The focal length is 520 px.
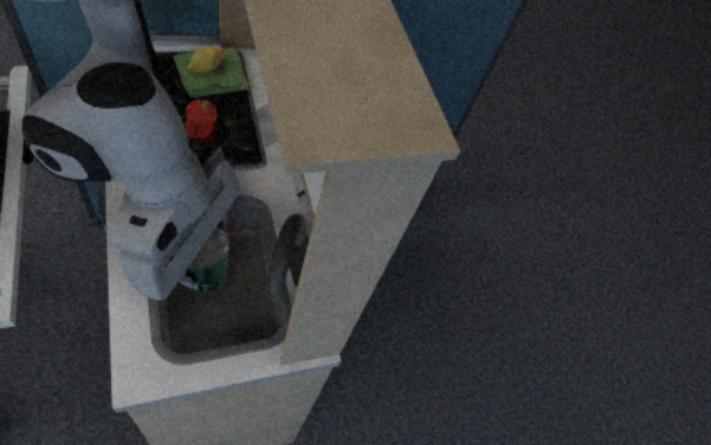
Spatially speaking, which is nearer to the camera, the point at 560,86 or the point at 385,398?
the point at 385,398

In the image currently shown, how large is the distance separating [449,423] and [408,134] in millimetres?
1155

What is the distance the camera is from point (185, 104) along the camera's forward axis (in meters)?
0.86

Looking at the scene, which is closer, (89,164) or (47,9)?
(89,164)

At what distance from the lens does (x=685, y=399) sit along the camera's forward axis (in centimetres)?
148.6

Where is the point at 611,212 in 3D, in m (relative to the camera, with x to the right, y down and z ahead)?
(0.912, -0.037, 1.834)

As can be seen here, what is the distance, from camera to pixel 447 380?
54.14 inches

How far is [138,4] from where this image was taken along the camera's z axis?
0.54m

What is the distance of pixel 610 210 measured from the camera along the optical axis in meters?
1.84

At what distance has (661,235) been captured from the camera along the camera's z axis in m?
1.82

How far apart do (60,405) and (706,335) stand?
1.83m

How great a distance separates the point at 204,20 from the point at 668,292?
161.2cm

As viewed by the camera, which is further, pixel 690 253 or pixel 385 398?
pixel 690 253

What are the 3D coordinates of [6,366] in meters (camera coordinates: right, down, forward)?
(-0.801, 0.330, 1.182)

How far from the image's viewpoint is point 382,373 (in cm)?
135.0

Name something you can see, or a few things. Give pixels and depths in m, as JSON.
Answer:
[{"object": "yellow produce", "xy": [206, 54], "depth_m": 0.871}, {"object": "red bell pepper", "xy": [197, 123], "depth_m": 0.797}, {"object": "green folded cloth", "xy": [222, 74], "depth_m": 0.900}]

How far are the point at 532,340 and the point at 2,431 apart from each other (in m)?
1.34

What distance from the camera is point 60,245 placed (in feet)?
4.47
